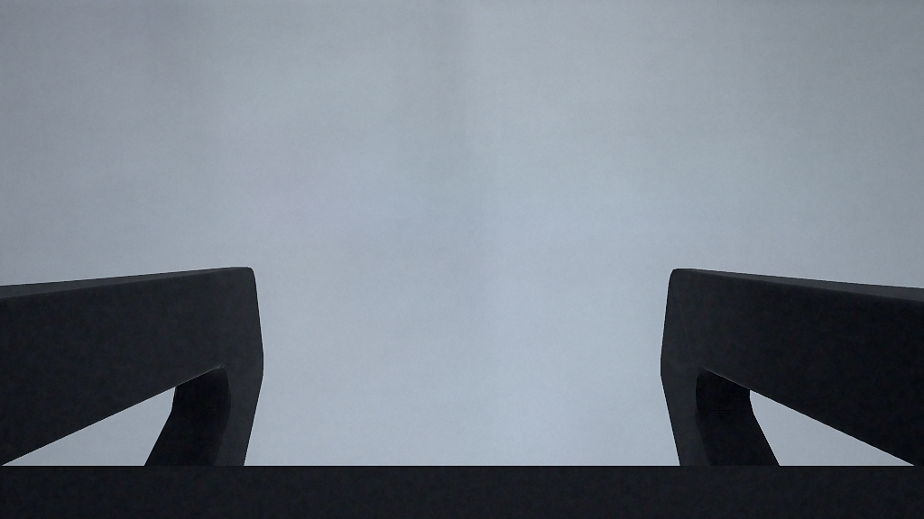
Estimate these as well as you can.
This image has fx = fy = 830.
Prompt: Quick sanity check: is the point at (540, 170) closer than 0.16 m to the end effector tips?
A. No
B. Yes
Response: B

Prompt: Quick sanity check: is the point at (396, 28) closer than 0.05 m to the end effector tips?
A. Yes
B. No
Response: B

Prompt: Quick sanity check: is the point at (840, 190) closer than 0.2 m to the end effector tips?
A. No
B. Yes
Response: B

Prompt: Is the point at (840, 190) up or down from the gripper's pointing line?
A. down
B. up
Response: A

